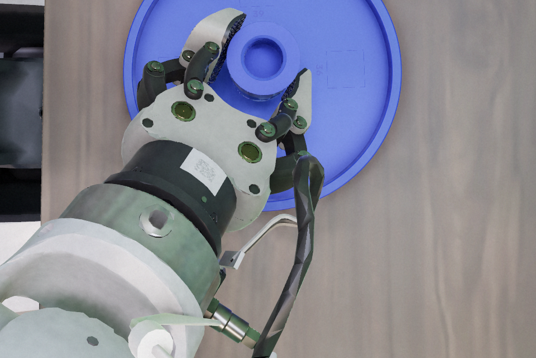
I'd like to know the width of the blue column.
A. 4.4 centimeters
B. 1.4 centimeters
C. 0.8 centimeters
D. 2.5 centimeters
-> A
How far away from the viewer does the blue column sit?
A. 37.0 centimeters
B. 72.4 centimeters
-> A
